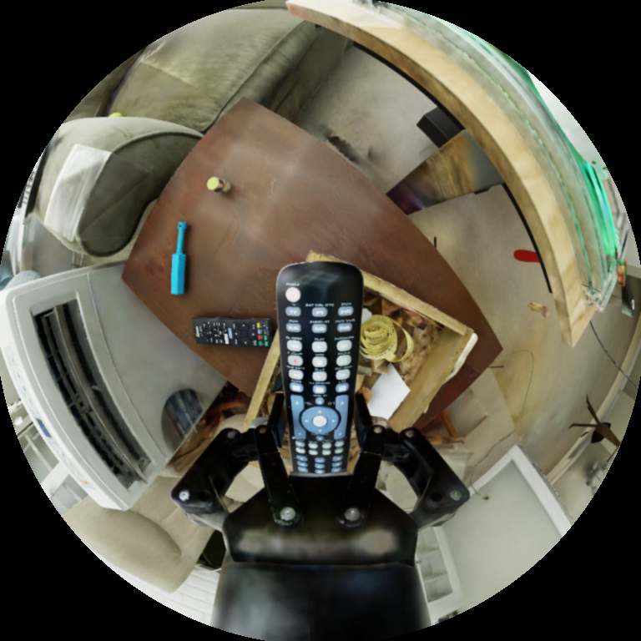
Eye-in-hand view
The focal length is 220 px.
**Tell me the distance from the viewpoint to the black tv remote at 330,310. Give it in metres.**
0.119 metres

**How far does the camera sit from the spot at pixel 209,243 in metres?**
0.292 metres

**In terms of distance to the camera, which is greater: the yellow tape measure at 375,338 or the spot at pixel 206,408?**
The spot at pixel 206,408

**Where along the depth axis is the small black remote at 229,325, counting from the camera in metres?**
0.311 metres

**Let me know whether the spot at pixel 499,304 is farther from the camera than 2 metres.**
No

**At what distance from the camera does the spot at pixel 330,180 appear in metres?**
0.267 metres

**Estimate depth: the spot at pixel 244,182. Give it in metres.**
0.266 metres

